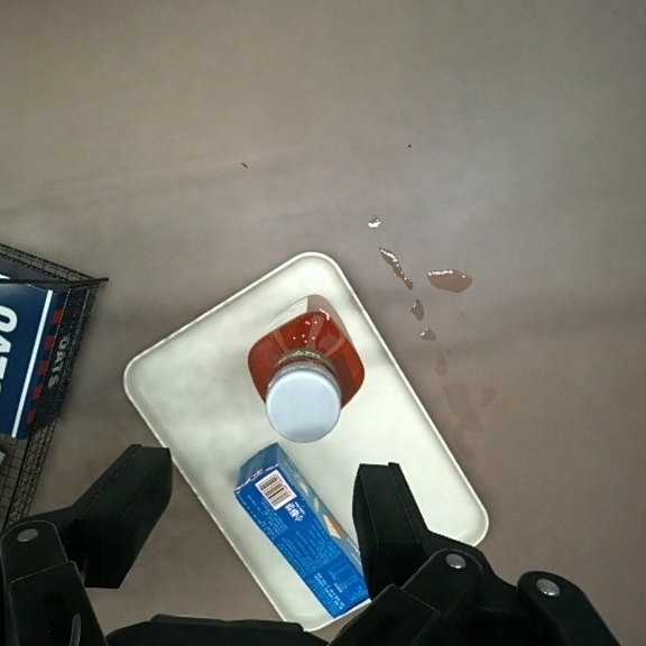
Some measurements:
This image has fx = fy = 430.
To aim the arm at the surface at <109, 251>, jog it 19.7 centimetres to the left and 9.4 centimetres up.
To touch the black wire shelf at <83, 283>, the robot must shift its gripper 20.0 centimetres to the left, 6.3 centimetres up and 24.6 centimetres forward.
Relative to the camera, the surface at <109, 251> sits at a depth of 45.7 centimetres.
